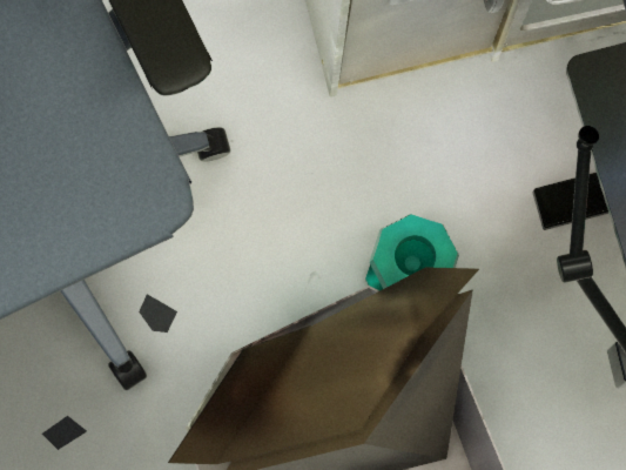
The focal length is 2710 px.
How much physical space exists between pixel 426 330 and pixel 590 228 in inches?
26.09

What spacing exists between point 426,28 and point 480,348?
1.832 ft

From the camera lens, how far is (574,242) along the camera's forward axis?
3460mm

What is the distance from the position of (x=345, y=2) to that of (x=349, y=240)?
67.0cm

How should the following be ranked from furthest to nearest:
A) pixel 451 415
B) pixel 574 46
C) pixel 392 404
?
1. pixel 574 46
2. pixel 451 415
3. pixel 392 404

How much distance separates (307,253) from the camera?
14.391ft

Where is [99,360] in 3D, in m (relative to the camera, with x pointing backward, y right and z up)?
(-4.352, -0.343, -0.201)

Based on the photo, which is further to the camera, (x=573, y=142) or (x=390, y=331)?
(x=573, y=142)

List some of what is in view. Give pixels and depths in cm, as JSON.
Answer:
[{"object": "box", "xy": [352, 416], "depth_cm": 380.2}]

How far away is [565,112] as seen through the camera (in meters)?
4.43

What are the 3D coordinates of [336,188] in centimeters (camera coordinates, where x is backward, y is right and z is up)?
(-440.4, 3.8, 7.5)

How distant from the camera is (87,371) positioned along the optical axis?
4348mm

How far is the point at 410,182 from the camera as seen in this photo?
14.464 feet

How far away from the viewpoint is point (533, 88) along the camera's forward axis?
4.44m

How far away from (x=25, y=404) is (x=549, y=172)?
0.93 m

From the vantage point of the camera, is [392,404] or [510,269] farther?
[510,269]

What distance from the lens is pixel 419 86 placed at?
4.43 m

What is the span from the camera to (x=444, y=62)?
4391 mm
